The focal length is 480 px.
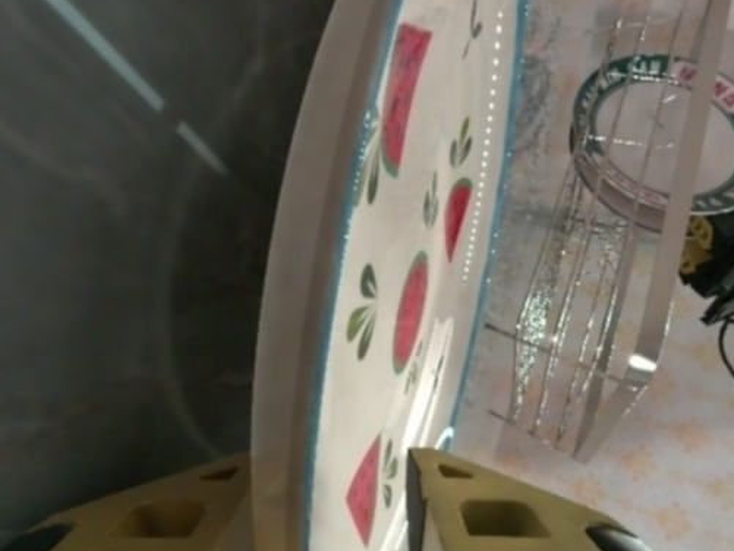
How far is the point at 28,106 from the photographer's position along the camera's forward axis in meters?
0.057

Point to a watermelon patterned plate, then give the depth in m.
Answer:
(323,415), 0.091 m

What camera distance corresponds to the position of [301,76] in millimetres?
105

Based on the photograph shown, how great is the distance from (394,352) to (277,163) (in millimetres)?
67

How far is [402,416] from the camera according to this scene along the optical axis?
178mm

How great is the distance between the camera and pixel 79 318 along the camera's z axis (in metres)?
0.067

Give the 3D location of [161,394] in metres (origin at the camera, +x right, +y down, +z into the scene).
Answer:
(-0.037, 0.022, 0.084)

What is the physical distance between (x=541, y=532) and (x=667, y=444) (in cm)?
92.3

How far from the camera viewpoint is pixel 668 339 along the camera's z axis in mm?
876

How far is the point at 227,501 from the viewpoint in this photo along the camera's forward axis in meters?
0.067

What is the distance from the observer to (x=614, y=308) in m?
0.652

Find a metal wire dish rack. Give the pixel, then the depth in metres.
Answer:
(598, 433), 0.440 metres

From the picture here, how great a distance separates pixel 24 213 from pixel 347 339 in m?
0.063

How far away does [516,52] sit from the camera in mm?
189

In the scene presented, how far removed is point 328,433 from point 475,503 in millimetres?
38

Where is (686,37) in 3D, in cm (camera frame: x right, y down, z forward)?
(35.6, -26.3, 59.4)

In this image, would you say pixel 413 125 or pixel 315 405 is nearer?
pixel 315 405

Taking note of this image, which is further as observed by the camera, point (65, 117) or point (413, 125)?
point (413, 125)

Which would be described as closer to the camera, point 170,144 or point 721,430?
point 170,144
